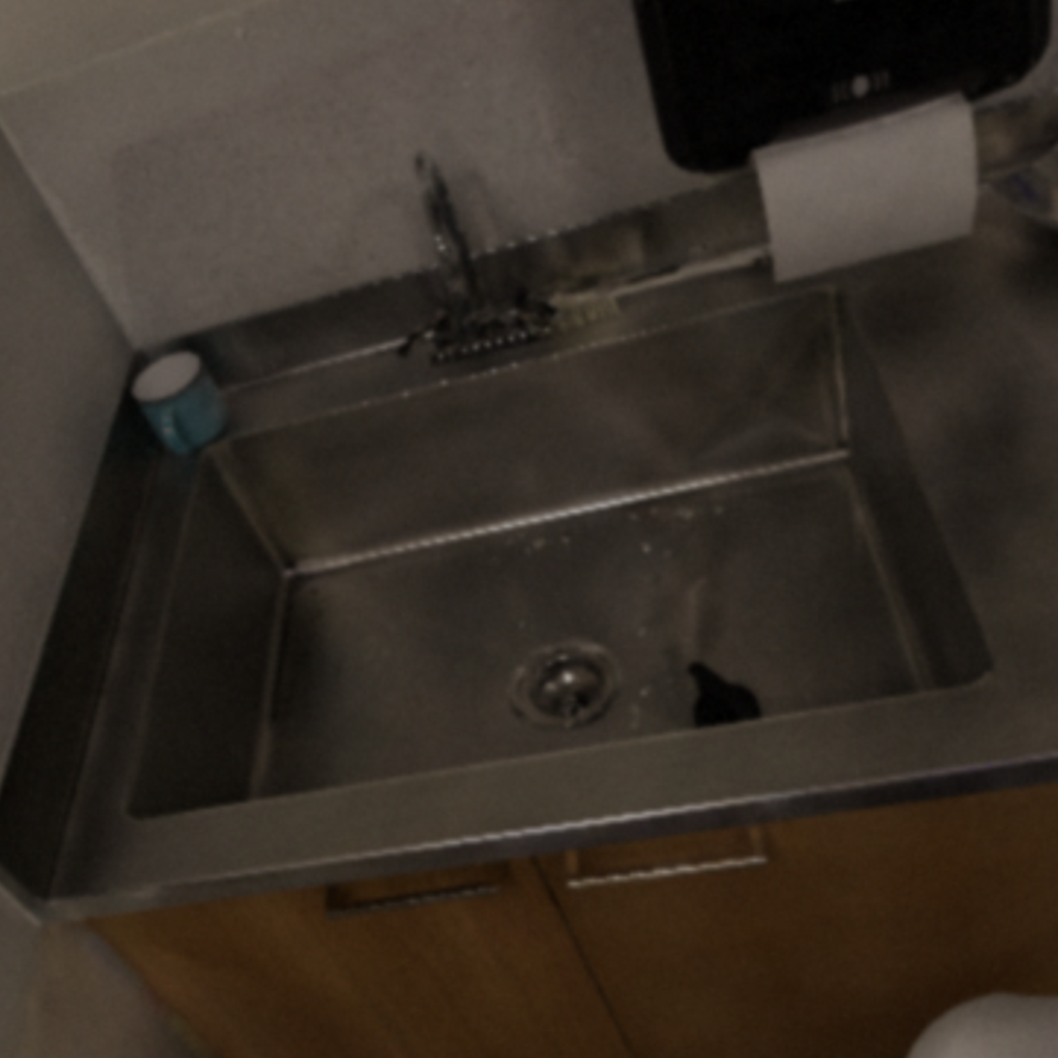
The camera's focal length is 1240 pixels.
Input: will need to grip the blue mug seen at (x=186, y=423), how wide is it
Output: ~0.09 metres.
Input: Identify the one closer to the camera: the paper towel seen at (x=851, y=206) or the blue mug seen at (x=186, y=423).
Output: The paper towel.
Input: Compute the depth of the faucet seen at (x=444, y=350) in camera coordinates.
Output: ~1.51 metres.
Input: Check the length of the blue mug seen at (x=186, y=423).
Output: ~0.13 metres.
